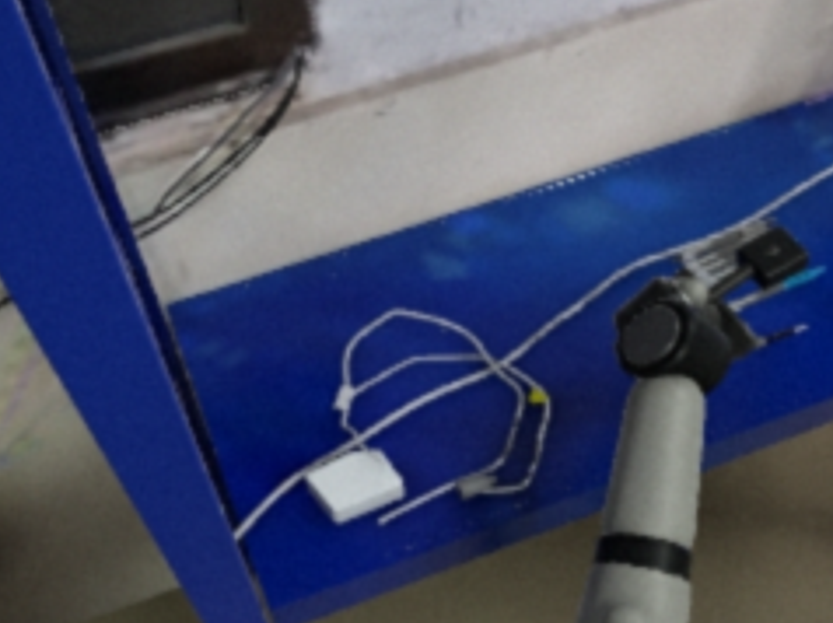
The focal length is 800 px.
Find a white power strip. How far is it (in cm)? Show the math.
Position in the image: (358, 484)
Edges: (318, 503), (391, 467)
Size in the image = sqrt((391 - 318)^2 + (503 - 467)^2) = 81 px
Physical size: about 7.6 cm
Depth = focal length * physical size / size in the image = 800 * 7.6 / 81 = 75.1 cm
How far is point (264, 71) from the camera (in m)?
0.78
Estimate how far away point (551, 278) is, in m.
0.90
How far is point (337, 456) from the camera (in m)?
0.79
